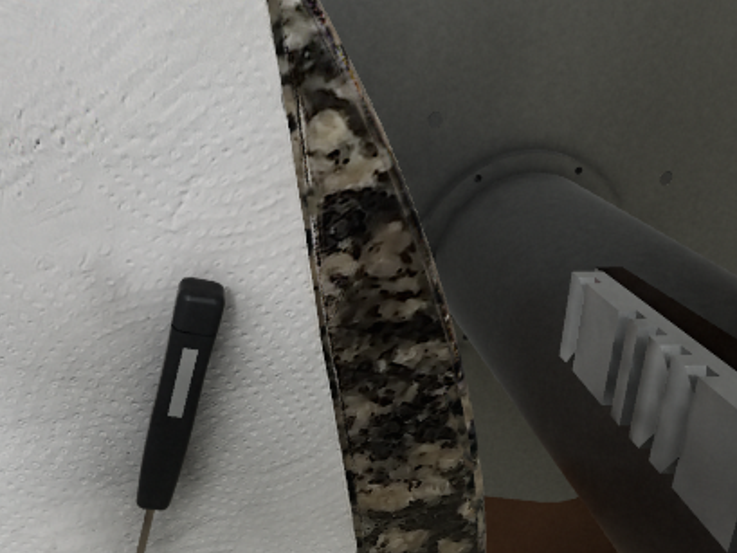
What is the distance between the camera and pixel (433,308) in cm? Roughly is fine. Write numbers in words.
Answer:
fifteen centimetres
quick q: the black screwdriver seen at (163,451) under 6 centimetres from the cam? Yes or no?
Answer:
no
How far from the camera would you say pixel (154,449) is in cm? Roughly is fine. Write numbers in words.
Answer:
thirteen centimetres
i need the depth for pixel (462,380)
(in cm) Roughly is fine. Write numbers in words.
Answer:
sixteen centimetres
Tell me how far into the scene pixel (166,467) sits, measured from the camera. (in cm) Roughly is fine. Write numbers in words.
Answer:
fourteen centimetres
